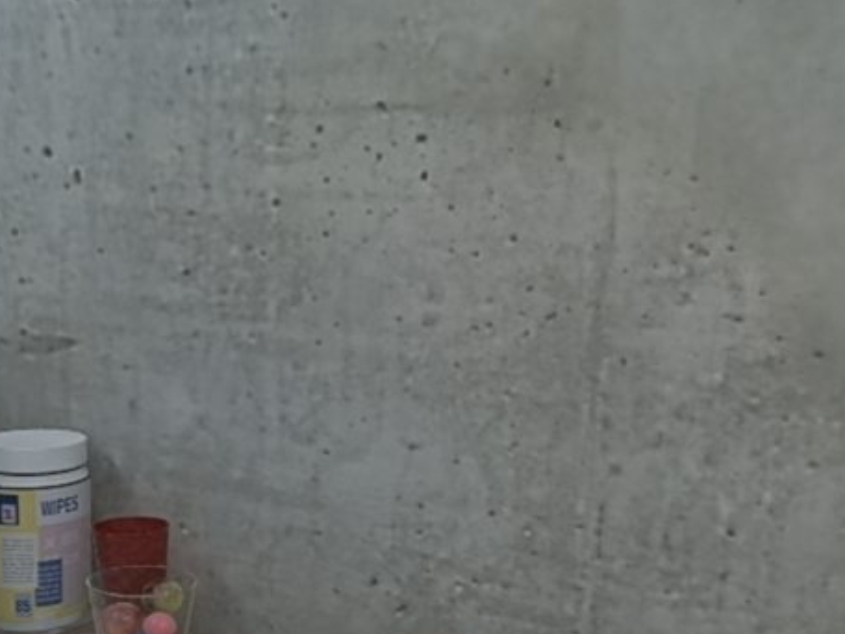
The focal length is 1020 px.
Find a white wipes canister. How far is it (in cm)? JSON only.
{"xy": [52, 538], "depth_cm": 110.1}
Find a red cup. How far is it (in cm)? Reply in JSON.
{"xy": [115, 542], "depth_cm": 103.4}
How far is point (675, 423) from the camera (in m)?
0.872
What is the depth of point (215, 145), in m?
1.064
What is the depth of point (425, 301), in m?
0.970
